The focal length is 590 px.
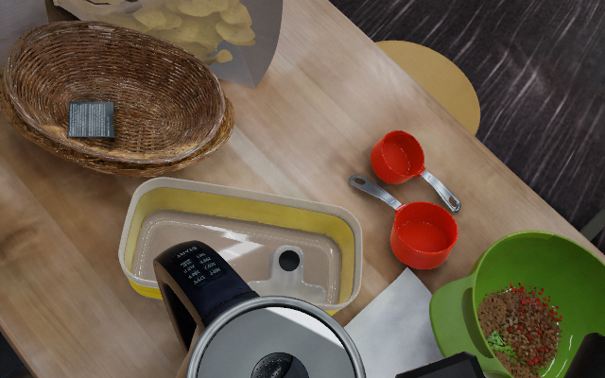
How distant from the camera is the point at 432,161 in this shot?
77.3 centimetres

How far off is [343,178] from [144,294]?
279 mm

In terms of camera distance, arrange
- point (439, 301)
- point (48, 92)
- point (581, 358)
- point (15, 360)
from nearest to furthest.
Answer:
point (581, 358) → point (439, 301) → point (48, 92) → point (15, 360)

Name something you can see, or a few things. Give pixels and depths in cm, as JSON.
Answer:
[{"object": "brown basket", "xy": [201, 120], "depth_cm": 67.0}, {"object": "smaller red measuring cup", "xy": [396, 165], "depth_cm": 74.7}, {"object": "small black packet", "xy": [90, 117], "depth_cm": 64.2}]

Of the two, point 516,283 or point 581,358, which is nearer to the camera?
point 581,358

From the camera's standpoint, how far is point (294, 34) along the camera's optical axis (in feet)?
2.732

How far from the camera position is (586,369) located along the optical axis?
12.84 inches

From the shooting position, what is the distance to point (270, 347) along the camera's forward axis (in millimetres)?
382

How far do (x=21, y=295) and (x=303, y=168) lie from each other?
0.339 metres

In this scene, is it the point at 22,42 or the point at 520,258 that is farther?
the point at 520,258

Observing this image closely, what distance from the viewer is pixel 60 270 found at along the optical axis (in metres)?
0.603

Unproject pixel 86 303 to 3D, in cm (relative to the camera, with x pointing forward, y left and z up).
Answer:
(59.2, 21.6, -11.5)

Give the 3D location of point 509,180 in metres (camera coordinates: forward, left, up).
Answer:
(0.783, -0.274, 0.011)

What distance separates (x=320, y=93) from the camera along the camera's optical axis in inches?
31.11

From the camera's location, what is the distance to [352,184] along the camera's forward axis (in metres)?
0.721

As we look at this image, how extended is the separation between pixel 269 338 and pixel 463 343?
253 millimetres

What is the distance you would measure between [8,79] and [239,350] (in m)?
0.401

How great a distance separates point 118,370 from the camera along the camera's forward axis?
567 millimetres
